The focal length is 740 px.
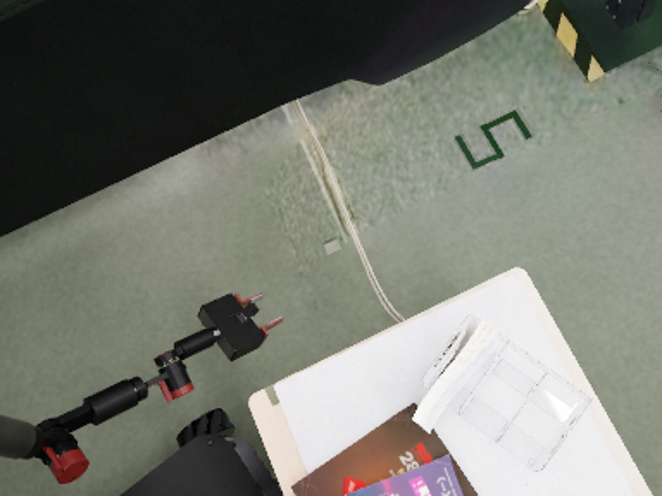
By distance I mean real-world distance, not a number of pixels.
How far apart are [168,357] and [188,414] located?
0.582m

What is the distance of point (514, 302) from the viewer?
4.441 feet

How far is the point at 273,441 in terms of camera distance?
1.385m

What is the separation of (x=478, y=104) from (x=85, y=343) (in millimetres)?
1381

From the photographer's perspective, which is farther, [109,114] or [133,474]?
[133,474]

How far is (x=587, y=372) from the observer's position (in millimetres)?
1943

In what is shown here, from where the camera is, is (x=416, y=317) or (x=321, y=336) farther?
(x=321, y=336)

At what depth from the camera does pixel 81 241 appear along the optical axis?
232.5 cm

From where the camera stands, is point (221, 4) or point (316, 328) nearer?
point (221, 4)

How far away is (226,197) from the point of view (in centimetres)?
228.0

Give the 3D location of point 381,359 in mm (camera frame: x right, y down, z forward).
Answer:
(95, 207, 1368)

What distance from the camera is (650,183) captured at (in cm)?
205.5

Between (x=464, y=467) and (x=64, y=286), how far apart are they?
1.478 metres

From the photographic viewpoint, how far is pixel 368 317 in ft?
6.866

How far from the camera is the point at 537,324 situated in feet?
4.379

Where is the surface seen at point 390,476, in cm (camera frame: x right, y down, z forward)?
(10.5, 40.4, 130.0)

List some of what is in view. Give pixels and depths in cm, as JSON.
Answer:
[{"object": "brown magazine", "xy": [409, 452], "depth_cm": 130.5}, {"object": "thick book", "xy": [476, 347], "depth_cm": 108.1}]

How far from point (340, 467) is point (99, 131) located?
114.2cm
